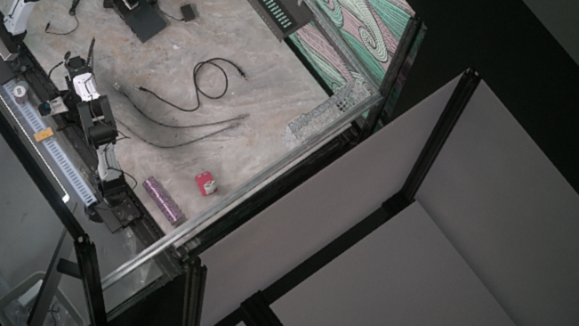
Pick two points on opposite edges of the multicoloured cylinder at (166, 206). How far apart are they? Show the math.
Physical size ≈ 17.0 cm
Endpoints: (146, 179), (178, 222)
Size in pixels = √((178 − 146)² + (222 − 179)²) = 54 px
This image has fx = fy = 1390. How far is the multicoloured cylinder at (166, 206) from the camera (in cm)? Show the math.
Distance from the camera = focal length × physical size ÷ size in pixels = 1390 × 17.0 ÷ 54 = 437.6 cm
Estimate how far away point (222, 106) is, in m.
4.489
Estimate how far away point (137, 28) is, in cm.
454.2
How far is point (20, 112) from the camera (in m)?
4.441
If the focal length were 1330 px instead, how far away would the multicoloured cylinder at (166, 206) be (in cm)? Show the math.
Distance from the camera = focal length × physical size ÷ size in pixels = 1330 × 17.0 ÷ 54 = 418.7 cm
